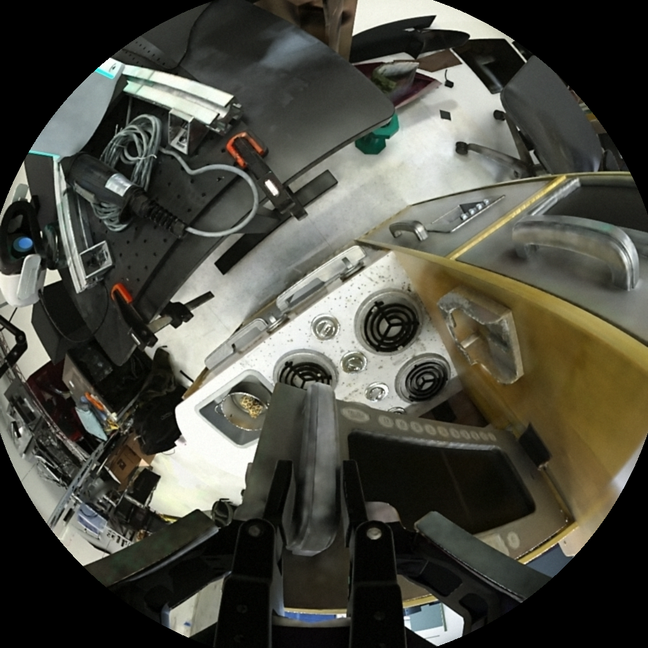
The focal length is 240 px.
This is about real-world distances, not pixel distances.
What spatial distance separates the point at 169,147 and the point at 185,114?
0.211 feet

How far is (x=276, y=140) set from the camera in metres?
0.20

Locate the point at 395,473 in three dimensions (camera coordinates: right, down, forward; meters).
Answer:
(0.052, 0.109, 0.142)

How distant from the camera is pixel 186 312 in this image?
363 millimetres

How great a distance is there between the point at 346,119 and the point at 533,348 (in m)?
0.28

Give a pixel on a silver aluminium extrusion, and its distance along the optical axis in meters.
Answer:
(199, 106), 0.141 meters

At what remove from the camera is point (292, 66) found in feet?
0.53

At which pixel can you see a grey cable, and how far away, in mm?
(143, 158), 168 mm

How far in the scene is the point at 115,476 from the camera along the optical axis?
0.79 meters

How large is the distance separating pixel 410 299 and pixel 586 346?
0.35 m

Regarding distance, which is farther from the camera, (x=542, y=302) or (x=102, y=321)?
(x=102, y=321)

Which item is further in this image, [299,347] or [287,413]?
[299,347]

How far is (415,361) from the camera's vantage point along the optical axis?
454 mm

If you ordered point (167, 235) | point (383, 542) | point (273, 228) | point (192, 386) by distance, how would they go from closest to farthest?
point (383, 542), point (167, 235), point (192, 386), point (273, 228)

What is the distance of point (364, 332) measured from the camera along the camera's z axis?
41.9cm

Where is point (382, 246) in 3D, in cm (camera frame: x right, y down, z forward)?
(11.8, -15.6, 44.8)

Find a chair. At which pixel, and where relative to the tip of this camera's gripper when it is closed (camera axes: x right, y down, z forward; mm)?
(526, 166), offset (887, -762, 490)

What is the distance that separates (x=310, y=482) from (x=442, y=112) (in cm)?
128.9

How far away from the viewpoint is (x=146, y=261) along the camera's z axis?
240mm

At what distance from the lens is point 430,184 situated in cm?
80.6
